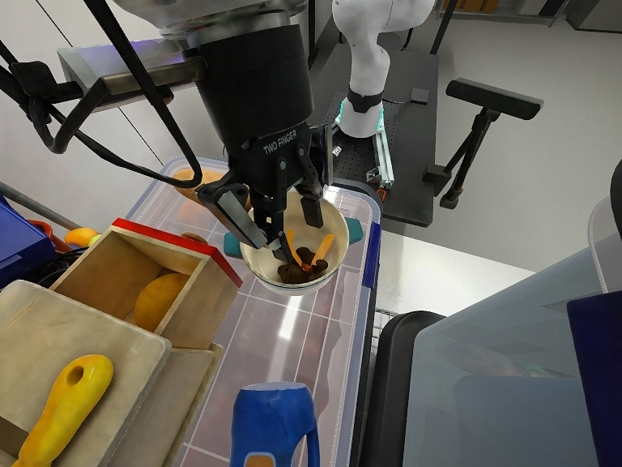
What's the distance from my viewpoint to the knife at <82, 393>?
Roughly 0.12 m

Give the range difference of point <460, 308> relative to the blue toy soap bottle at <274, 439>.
Roughly 1.08 m

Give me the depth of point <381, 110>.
Roughly 0.75 m

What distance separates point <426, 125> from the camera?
Roughly 0.93 m

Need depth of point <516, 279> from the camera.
Roughly 1.33 m

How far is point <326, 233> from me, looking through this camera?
Roughly 0.31 m

